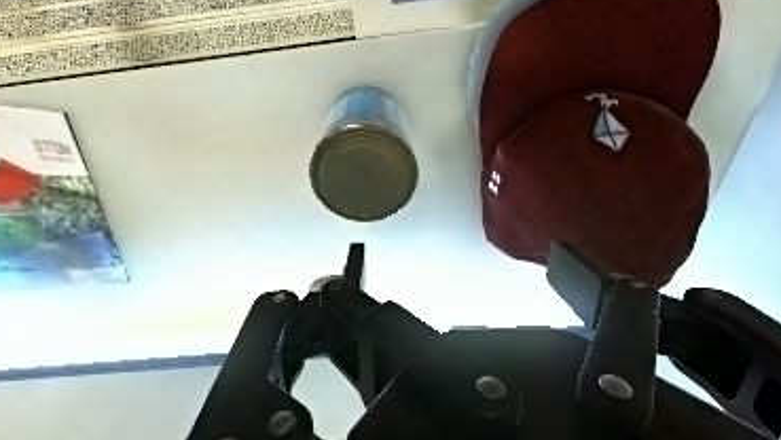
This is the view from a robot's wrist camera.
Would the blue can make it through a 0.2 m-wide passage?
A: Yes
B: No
A
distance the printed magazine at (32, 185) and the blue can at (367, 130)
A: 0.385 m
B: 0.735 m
A
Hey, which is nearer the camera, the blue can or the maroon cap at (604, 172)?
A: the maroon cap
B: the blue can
B
